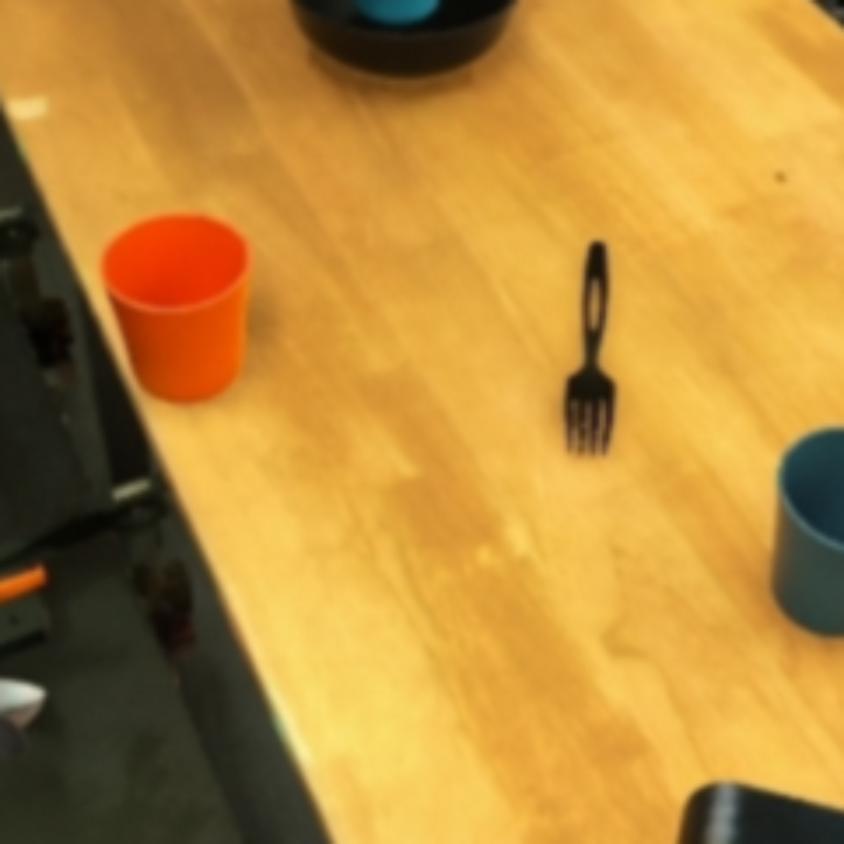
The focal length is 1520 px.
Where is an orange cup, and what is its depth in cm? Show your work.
Location: (201, 320)
Edges: (175, 213), (175, 401)
Span in the image = 401 - 213 = 188 px
Actual span ≈ 10.2 cm
Depth = focal length × actual span / span in the image = 1520 × 10.2 / 188 = 82.5 cm
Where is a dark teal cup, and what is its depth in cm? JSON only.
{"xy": [824, 565], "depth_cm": 69.8}
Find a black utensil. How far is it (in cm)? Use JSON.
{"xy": [593, 376], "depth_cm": 85.2}
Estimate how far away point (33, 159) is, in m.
0.98
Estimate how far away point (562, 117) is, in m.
1.06
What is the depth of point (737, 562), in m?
0.78
